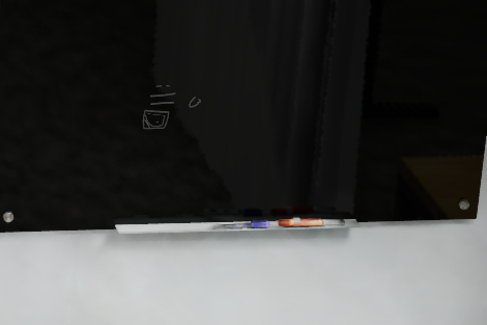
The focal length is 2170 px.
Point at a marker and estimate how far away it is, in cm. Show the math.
Position in the image: (331, 221)
Endpoints: (277, 222), (345, 222)
Apparent size = 345 - 277 = 68 px
Real size ≈ 16.3 cm
Depth = focal length * real size / apparent size = 2170 * 16.3 / 68 = 520.2 cm
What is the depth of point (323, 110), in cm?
504.4
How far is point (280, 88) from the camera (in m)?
5.001
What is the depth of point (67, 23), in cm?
483.8
